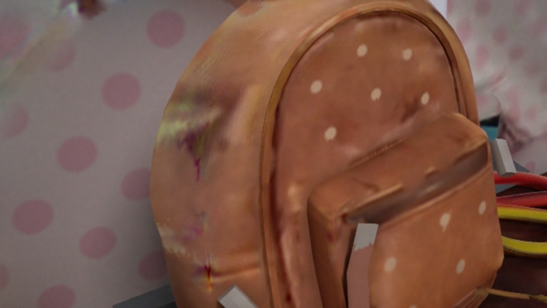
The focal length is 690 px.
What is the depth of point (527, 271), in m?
0.465
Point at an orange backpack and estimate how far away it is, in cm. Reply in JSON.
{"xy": [331, 128], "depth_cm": 34.0}
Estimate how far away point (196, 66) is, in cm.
33.2
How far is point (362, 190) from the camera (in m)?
0.332
